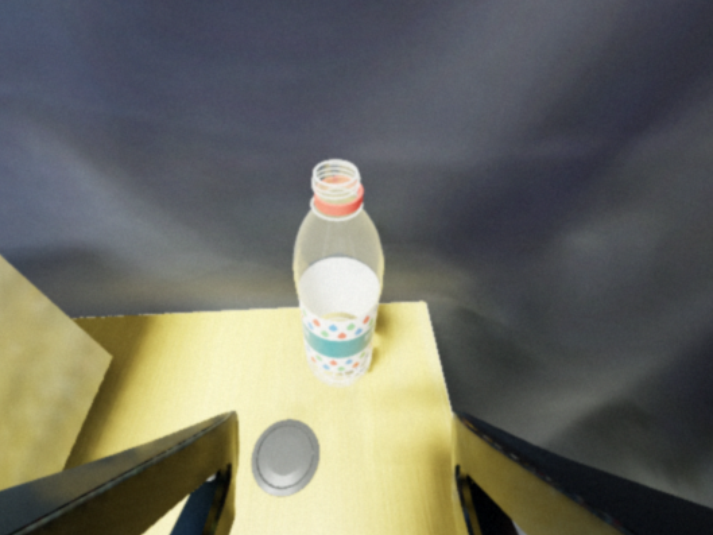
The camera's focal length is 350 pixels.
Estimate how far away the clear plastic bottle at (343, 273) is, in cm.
23.6
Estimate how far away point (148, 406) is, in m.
0.327
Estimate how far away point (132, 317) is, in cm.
39.2
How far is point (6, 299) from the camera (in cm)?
23.0
